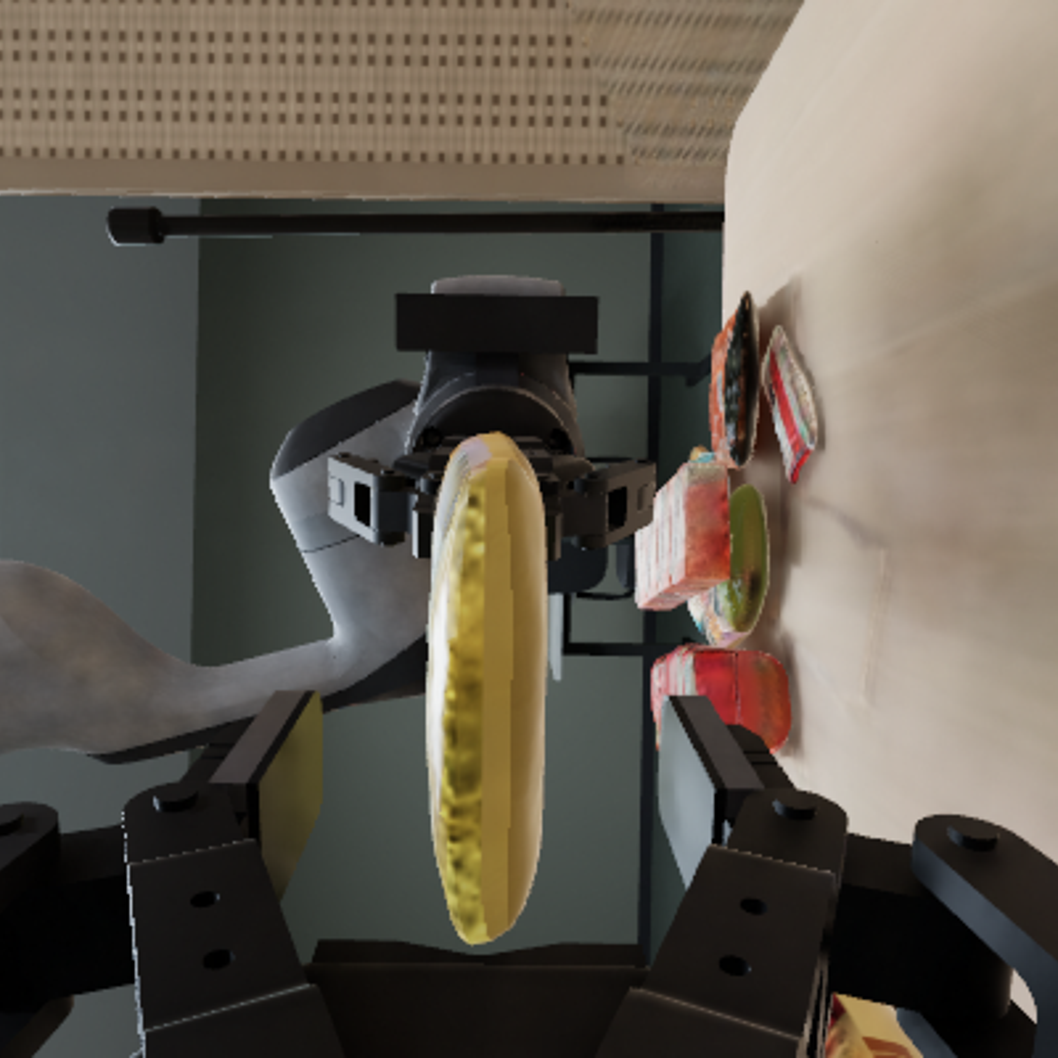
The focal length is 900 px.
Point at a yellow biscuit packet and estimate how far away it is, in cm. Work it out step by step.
Position in the image: (503, 847)
Edge pixels: (479, 943), (492, 434)
Size in pixels = √((492 - 479)² + (943 - 434)²) = 509 px
Actual size ≈ 9.9 cm
Distance from the camera = focal length · actual size / size in pixels = 900 · 9.9 / 509 = 17.5 cm
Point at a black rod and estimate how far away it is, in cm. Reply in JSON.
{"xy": [122, 223], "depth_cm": 90.4}
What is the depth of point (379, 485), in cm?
30.9
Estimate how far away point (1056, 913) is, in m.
0.088
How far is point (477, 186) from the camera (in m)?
0.965
